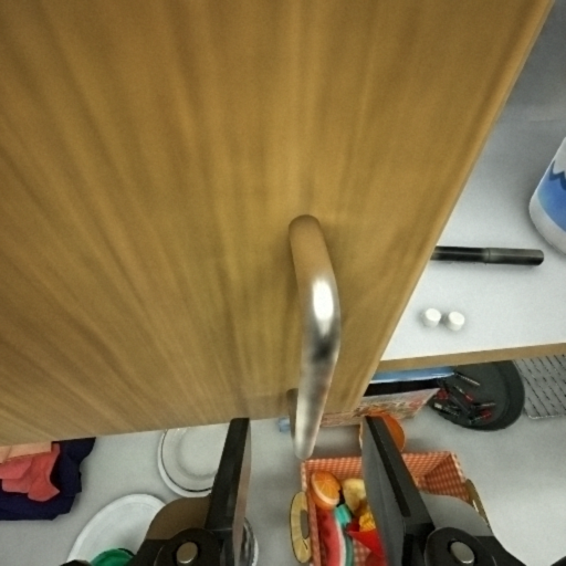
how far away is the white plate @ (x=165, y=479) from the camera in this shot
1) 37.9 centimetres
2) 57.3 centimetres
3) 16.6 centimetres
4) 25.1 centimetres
2
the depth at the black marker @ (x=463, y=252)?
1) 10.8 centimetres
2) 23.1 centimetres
2
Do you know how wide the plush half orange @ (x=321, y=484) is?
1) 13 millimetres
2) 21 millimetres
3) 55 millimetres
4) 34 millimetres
3
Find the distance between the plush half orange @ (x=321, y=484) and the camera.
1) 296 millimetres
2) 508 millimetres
2
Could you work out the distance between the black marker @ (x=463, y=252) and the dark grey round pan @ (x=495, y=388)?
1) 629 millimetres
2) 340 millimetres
1
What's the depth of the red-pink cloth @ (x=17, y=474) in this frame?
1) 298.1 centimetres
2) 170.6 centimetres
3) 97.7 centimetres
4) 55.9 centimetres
4
